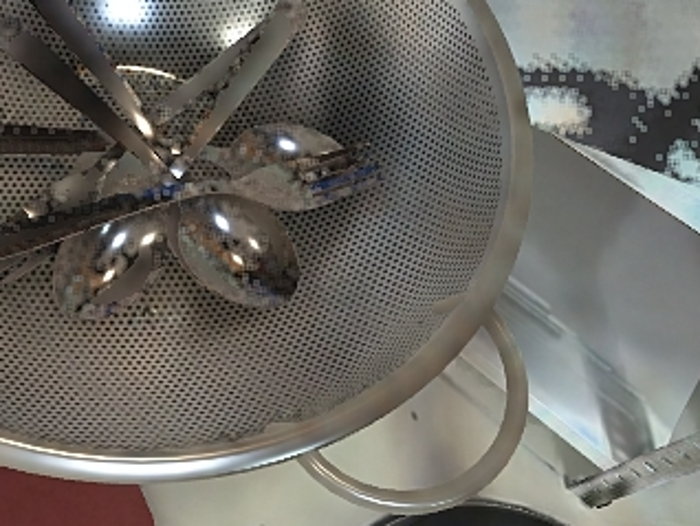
the point at (421, 474) range from camera (inches): 33.8
depth to the point at (397, 168) (inches): 13.5
true distance the point at (212, 342) to the point at (421, 474) (inches): 23.1
